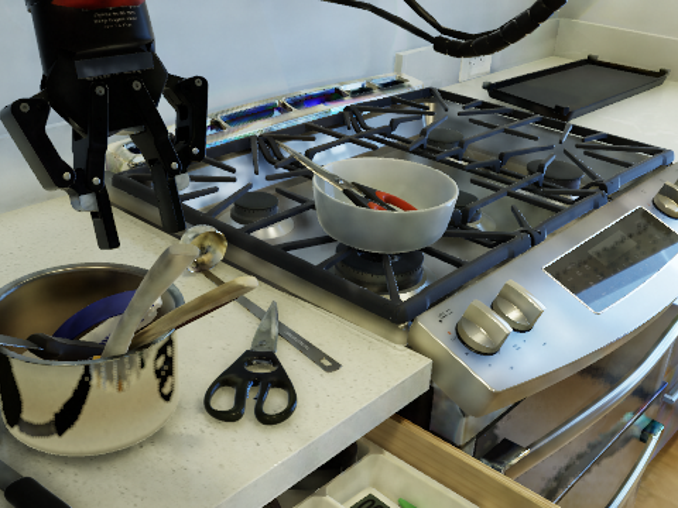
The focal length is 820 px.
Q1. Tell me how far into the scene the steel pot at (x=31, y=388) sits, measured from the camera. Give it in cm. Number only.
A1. 66

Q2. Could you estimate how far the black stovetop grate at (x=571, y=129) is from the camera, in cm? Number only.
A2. 150

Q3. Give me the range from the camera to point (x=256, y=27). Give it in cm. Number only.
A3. 140

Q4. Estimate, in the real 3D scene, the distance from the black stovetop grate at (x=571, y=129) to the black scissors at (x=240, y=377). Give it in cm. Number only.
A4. 94

